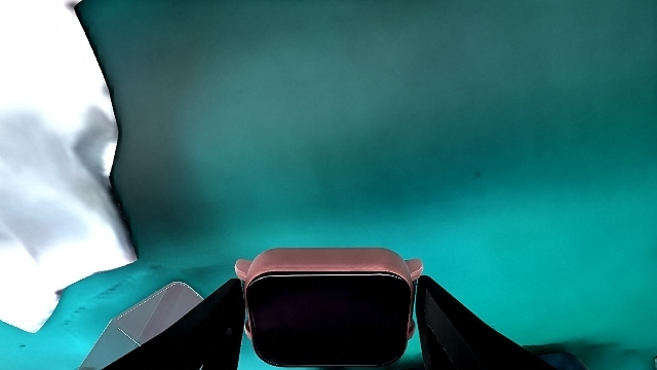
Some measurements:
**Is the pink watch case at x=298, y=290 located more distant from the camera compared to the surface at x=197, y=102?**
no

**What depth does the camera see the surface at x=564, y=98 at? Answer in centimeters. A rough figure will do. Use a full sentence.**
The distance from the camera to the surface at x=564, y=98 is 15 centimeters.

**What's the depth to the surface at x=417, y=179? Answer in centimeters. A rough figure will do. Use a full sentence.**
Seen from the camera, the surface at x=417, y=179 lies at a depth of 17 centimeters.

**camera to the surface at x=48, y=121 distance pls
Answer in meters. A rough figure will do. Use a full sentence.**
The camera is separated from the surface at x=48, y=121 by 0.16 meters.

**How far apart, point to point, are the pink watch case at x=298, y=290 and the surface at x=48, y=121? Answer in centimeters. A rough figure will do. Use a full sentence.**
The distance of the pink watch case at x=298, y=290 from the surface at x=48, y=121 is about 13 centimeters.

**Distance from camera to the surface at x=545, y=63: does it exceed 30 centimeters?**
no

